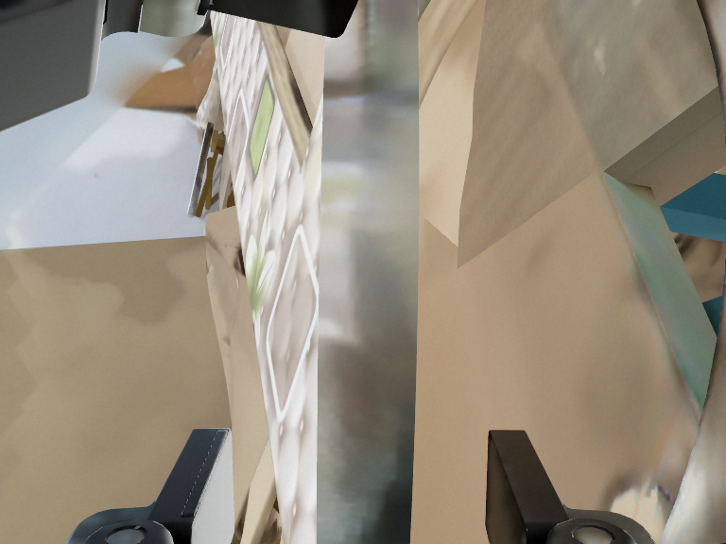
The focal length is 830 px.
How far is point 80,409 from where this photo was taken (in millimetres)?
1536

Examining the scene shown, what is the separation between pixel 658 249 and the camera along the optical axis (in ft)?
0.741

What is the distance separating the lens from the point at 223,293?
147.9 cm

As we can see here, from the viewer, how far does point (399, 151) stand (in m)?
0.153

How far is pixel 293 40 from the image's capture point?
66.2 centimetres

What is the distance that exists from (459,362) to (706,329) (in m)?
0.112

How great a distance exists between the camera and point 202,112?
6.558ft

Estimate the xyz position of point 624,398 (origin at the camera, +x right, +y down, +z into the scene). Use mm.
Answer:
(68, 33, 217)

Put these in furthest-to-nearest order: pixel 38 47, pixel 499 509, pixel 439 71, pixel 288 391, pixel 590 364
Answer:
pixel 288 391 > pixel 439 71 > pixel 590 364 > pixel 499 509 > pixel 38 47

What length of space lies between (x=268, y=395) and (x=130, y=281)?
131.0 centimetres

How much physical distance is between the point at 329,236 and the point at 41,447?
1.476 meters

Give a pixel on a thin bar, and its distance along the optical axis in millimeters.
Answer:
(196, 186), 1799 millimeters

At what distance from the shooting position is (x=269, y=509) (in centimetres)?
124.6

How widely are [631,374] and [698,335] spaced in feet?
0.063

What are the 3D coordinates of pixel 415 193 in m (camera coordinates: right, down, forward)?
(0.010, -0.014, 0.152)

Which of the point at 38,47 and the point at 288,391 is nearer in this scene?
the point at 38,47

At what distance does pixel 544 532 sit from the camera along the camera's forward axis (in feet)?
0.387

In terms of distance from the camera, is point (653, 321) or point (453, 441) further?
point (453, 441)
